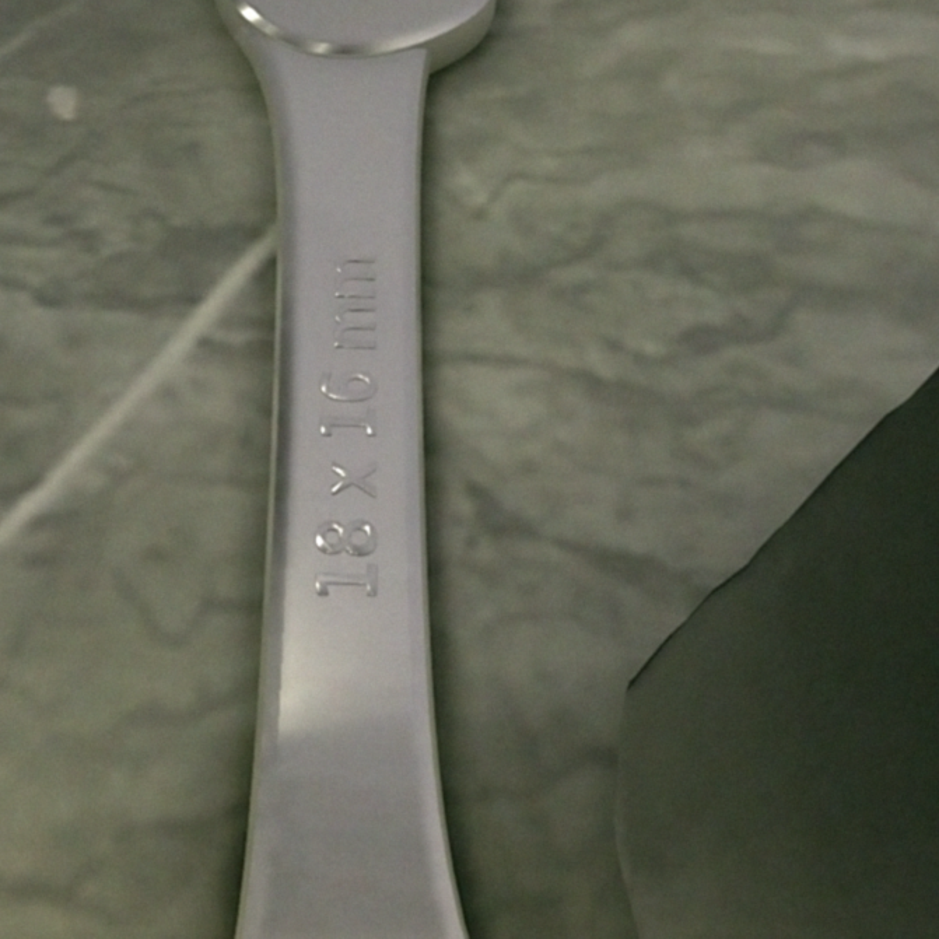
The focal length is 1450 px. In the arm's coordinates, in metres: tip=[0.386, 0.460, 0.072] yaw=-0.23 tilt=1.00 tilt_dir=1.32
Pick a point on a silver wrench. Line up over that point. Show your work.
Silver wrench: at (372, 756)
Spot straight below the gripper: (288, 860)
Error right in the image ≈ 0.007 m
Error up in the image ≈ 0.009 m
Image right, in the arm's axes = (cos(yaw), sin(yaw)) = (cos(-0.23), sin(-0.23)) = (0.974, -0.228)
Image up, in the arm's axes = (-sin(yaw), cos(yaw)) = (0.228, 0.974)
Move = error right × image right + error up × image up = 0.007 × (0.974, -0.228) + 0.009 × (0.228, 0.974) = (0.009, 0.007) m
New position = tip + move = (0.386, 0.460) + (0.009, 0.007) = (0.395, 0.467) m
Distance to move = √(0.009² + 0.007²) = 0.011 m
Lined up to begin with (within 0.02 m)? 0.011 < 0.02, so yes
